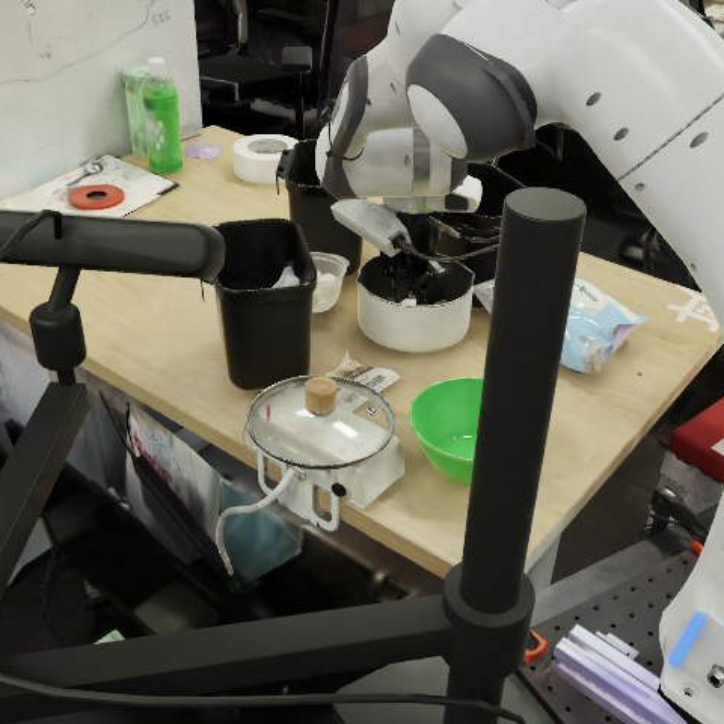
<question>How far away does the red tape roll at 113,199 sit from the point where this was shot?</question>
<answer>That's 162 centimeters.</answer>
<question>Which is closer: the green soap bottle at 156,106, the glass pot lid at 311,417?</question>
<answer>Looks like the glass pot lid.</answer>
<question>What is the maximum extent of the glass pot lid at 311,417?</question>
<answer>I'd say 17 centimeters.</answer>
